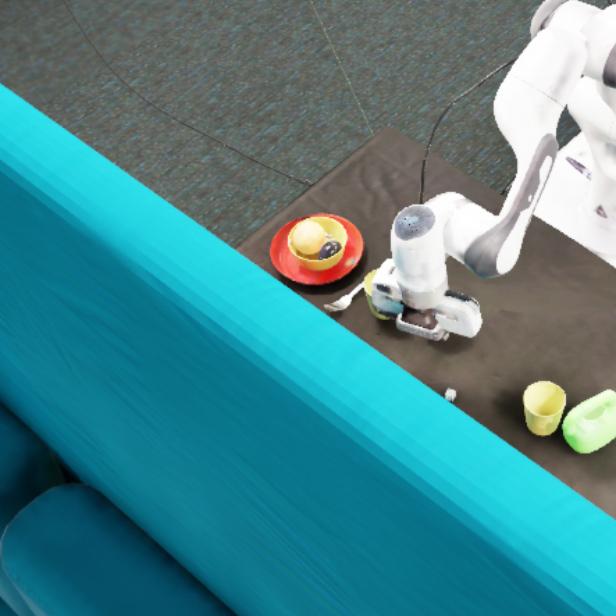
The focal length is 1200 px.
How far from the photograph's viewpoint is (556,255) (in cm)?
239.9

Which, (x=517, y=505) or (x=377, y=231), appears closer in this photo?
(x=517, y=505)

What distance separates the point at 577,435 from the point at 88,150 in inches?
44.68

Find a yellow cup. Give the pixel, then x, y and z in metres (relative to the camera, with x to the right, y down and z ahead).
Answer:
[548,408], at (0.439, 0.183, 2.156)

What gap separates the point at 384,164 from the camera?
8.556ft

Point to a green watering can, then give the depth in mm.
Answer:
[588, 427], 2047 mm

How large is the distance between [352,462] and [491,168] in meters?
2.427

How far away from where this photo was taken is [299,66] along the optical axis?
3.695 metres

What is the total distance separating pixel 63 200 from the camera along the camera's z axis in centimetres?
119.9

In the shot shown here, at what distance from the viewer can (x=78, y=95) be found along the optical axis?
12.181 feet

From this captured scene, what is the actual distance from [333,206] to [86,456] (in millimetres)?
1006

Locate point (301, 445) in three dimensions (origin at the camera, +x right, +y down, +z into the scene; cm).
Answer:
(-0.6, 12.5, 108.4)

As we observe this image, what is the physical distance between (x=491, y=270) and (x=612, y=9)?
53.4cm

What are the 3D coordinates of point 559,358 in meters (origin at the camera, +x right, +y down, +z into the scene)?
(0.477, 0.095, 2.242)

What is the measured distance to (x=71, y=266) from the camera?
1253 millimetres

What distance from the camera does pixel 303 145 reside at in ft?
11.410

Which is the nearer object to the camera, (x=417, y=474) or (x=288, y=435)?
(x=417, y=474)

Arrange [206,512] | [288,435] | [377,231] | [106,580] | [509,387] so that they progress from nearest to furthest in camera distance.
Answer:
1. [288,435]
2. [206,512]
3. [106,580]
4. [509,387]
5. [377,231]

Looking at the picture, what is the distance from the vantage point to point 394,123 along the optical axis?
137.67 inches
